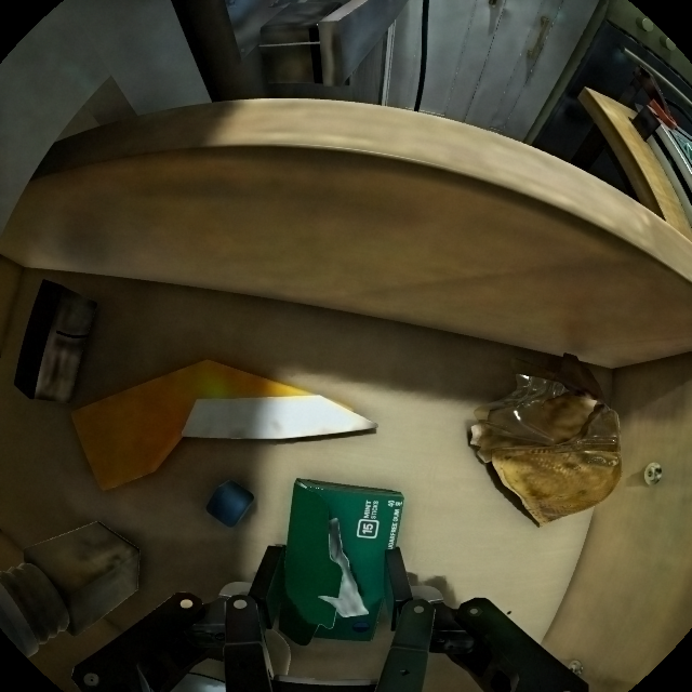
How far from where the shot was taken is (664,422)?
9.4 cm

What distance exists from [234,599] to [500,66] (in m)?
1.162

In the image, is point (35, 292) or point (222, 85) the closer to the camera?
point (222, 85)

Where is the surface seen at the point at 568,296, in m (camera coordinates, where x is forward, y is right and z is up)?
(0.081, 0.073, 0.016)

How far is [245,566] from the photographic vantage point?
126 mm

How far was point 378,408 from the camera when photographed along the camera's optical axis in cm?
14.2

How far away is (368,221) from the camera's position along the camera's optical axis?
0.072m

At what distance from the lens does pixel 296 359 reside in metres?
0.147

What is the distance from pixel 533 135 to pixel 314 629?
4.227ft

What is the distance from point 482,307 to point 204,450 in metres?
0.144

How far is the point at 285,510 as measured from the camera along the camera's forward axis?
0.133 m

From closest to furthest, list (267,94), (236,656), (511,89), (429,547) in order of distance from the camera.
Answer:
1. (236,656)
2. (267,94)
3. (429,547)
4. (511,89)

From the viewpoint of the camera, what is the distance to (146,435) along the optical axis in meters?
0.131

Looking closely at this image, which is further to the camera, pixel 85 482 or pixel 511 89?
pixel 511 89

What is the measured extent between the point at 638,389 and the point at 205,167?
219 mm

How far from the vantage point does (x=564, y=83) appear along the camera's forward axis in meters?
0.509

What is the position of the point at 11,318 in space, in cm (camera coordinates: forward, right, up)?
(15.4, -29.4, 2.4)
